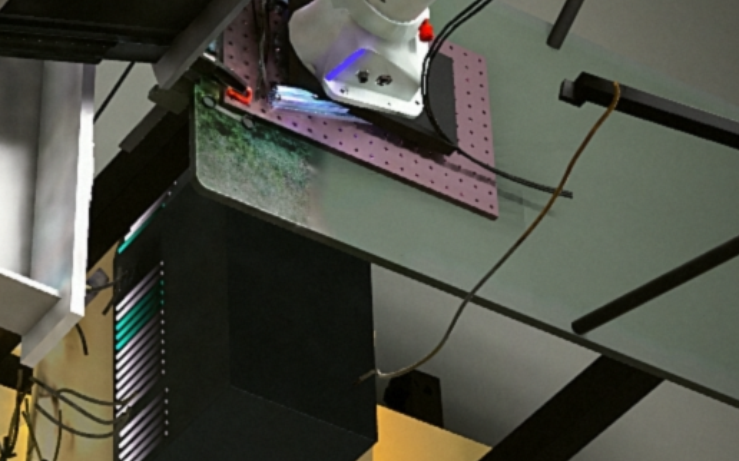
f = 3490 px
Measure the straight-line distance from point <489, 244> to point <597, 232>.
a) 0.2 metres
b) 0.4 metres
-> a)
How far is point <610, 188> located from point <291, 95>?
a) 0.6 metres
b) 0.4 metres
-> a)
Point <610, 188> is how far from the camera?
a) 5.1 metres
b) 2.6 metres
c) 1.3 metres
-> a)
Say the depth of point <291, 95>.
a) 2.7 metres
b) 0.9 metres
c) 1.6 metres
d) 4.8 metres
-> d)
For this image, is point <489, 244> less than 3 metres away from the camera?
a) Yes
b) No
-> b)
Tell me how far it is between point <616, 255> and point <520, 92>.
a) 0.8 metres
b) 0.5 metres
c) 0.3 metres
-> c)
Check whether the distance from the camera to point <597, 232> is below 3 metres.
a) No
b) Yes
-> a)
